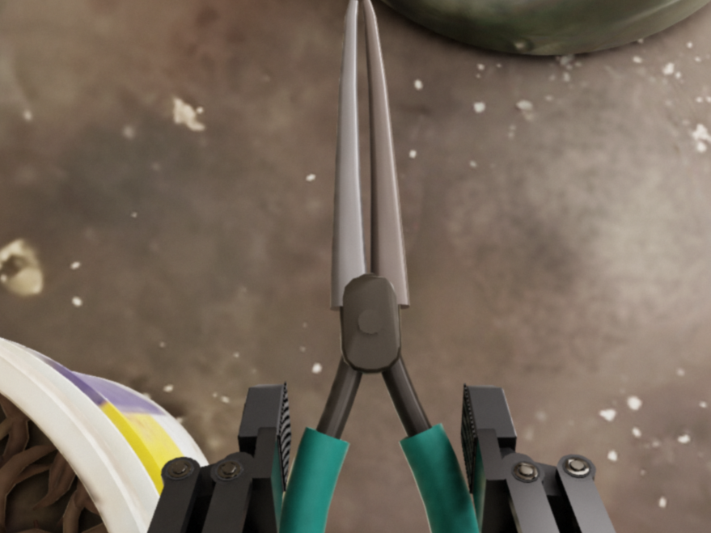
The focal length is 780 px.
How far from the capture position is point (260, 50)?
42.0cm

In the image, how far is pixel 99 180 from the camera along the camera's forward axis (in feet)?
1.34

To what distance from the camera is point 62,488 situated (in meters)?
0.31

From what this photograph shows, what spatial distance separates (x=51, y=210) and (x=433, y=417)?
22.6 centimetres

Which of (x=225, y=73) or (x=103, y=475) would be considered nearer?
(x=103, y=475)

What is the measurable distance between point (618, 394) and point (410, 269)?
122 millimetres

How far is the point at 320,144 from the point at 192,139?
0.225 feet

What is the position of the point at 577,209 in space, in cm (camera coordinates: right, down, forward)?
(11.6, -3.0, 40.5)

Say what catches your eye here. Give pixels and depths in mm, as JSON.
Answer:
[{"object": "needle nose pliers", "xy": [446, 501], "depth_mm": 173}]

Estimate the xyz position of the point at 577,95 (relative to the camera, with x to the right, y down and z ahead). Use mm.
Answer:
(118, -91, 414)

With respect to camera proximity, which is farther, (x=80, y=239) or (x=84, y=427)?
(x=80, y=239)

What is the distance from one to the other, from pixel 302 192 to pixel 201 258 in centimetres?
6.3

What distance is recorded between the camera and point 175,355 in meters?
0.40

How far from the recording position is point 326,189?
0.41 meters

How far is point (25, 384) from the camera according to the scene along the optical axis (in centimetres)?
20.5

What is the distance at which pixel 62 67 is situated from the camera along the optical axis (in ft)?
1.38

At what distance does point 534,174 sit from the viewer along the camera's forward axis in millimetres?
408
